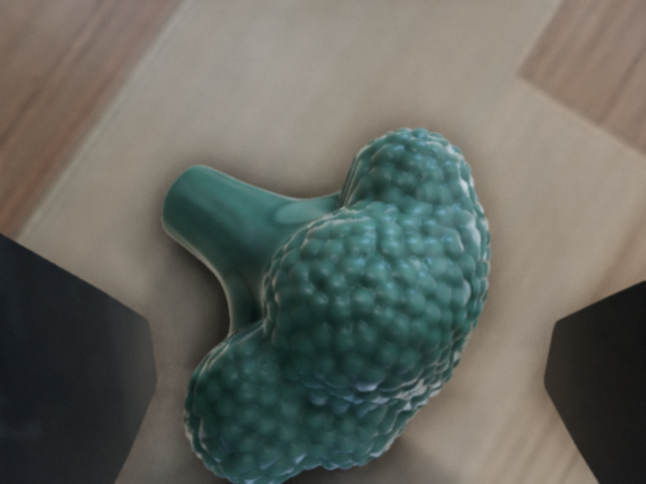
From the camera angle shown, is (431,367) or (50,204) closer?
(431,367)

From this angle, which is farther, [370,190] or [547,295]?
[547,295]

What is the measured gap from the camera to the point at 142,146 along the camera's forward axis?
107 mm

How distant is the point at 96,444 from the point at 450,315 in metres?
0.04

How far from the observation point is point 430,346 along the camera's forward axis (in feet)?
0.23

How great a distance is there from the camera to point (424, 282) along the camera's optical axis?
0.07 meters

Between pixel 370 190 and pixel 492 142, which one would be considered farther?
pixel 492 142

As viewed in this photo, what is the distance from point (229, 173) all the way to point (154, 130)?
0.052ft

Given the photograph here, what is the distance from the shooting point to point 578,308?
0.10 meters

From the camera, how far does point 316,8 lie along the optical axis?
11.0cm

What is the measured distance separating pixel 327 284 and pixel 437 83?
0.184 feet

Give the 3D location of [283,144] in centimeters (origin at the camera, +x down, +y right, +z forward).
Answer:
(-1.8, -0.7, 10.7)

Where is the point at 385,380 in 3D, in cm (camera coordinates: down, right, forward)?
(1.7, 0.7, 7.1)

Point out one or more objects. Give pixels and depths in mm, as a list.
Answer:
- green vegetable (319,376): 71 mm

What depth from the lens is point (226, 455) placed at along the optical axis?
0.08 meters

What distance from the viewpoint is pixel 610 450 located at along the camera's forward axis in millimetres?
71

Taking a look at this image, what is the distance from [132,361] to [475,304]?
47 mm

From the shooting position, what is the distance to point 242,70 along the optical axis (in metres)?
0.11
